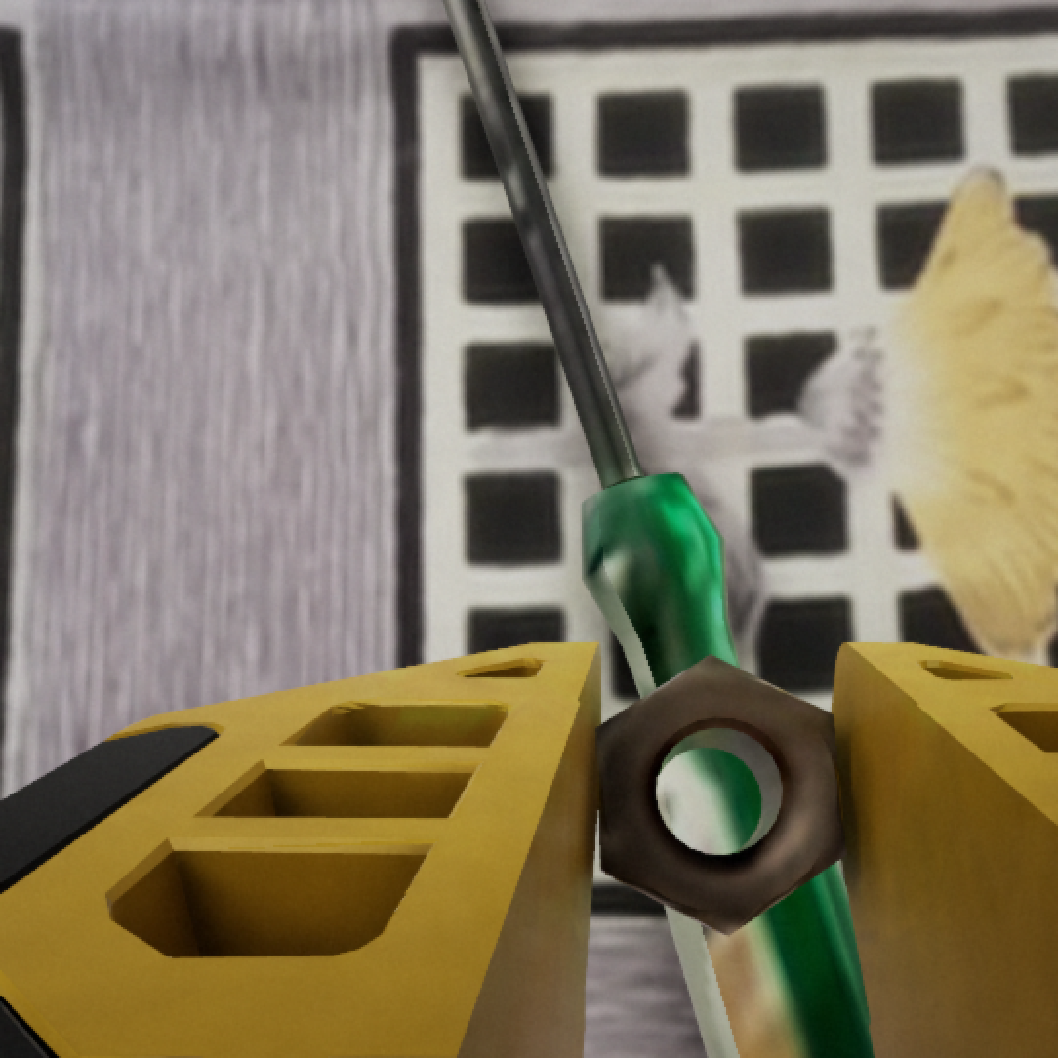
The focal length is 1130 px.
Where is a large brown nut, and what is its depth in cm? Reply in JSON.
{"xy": [813, 842], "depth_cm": 8.4}
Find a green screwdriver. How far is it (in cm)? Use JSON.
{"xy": [672, 535], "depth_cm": 14.4}
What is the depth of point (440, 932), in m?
0.039
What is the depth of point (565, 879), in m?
0.063
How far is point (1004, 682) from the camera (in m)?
0.075
